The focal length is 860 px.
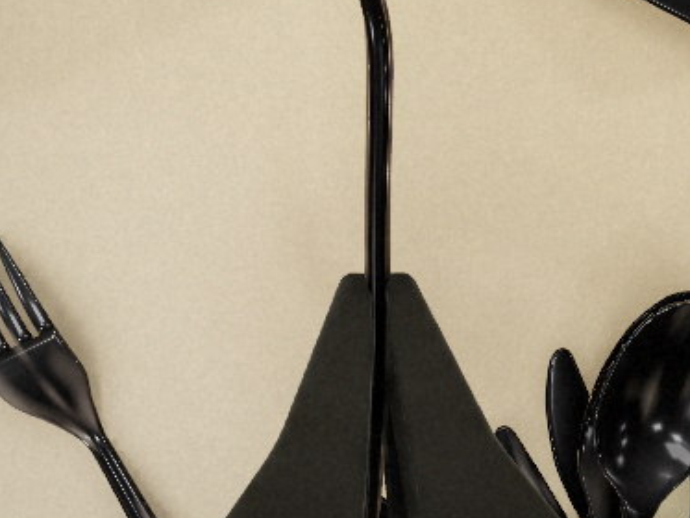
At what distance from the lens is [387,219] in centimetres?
9.7

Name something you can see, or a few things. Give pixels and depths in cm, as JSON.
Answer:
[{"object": "black fork", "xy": [32, 376], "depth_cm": 22.0}]

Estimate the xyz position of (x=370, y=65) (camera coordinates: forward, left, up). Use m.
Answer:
(0.085, -0.003, 0.019)

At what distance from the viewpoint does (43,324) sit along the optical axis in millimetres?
214

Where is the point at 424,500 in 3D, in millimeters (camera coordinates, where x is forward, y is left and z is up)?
(68, -6, -19)

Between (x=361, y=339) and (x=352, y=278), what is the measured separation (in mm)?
14

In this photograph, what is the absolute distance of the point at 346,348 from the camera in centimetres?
8.8

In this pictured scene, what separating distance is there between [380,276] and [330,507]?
36mm

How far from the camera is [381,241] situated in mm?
96

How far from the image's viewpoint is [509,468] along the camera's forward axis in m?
0.071

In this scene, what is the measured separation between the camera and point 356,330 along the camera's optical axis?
9.1 cm

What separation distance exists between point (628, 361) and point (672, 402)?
1.9 cm

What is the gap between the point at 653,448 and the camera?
0.213 meters

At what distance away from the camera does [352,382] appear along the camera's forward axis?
0.083m
